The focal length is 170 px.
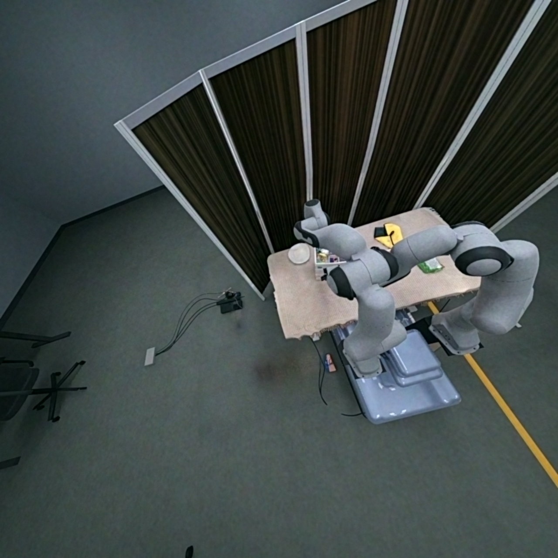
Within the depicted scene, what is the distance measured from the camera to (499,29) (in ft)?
2.20

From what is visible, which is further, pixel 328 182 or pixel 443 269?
pixel 328 182

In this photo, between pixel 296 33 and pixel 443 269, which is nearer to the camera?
pixel 296 33

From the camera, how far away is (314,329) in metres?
1.09

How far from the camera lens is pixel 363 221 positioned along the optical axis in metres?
1.92

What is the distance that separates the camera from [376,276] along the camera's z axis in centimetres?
50.8

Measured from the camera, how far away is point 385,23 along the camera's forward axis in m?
0.79

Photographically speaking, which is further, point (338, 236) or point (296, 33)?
point (296, 33)

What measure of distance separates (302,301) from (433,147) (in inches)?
50.26

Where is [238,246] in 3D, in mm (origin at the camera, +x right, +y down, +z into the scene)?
(-328, -268, 1352)

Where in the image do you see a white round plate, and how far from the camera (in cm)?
(294, 255), 140.3 cm

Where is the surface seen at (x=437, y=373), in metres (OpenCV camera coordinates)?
(0.851, 0.507, 0.893)

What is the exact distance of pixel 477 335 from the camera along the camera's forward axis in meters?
0.82

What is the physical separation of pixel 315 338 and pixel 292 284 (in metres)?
0.77

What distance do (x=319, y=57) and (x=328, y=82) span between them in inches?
4.19

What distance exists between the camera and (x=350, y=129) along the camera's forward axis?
1.12 metres

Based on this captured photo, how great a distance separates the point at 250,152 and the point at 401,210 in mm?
1388

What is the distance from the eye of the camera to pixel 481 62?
2.437ft
